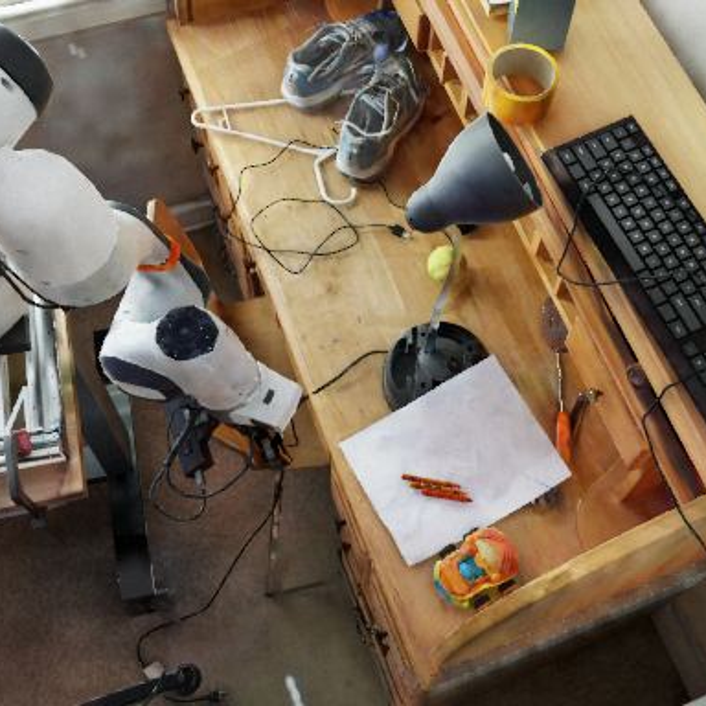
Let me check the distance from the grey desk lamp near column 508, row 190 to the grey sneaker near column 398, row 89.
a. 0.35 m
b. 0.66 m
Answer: b
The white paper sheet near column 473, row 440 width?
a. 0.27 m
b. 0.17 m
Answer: a
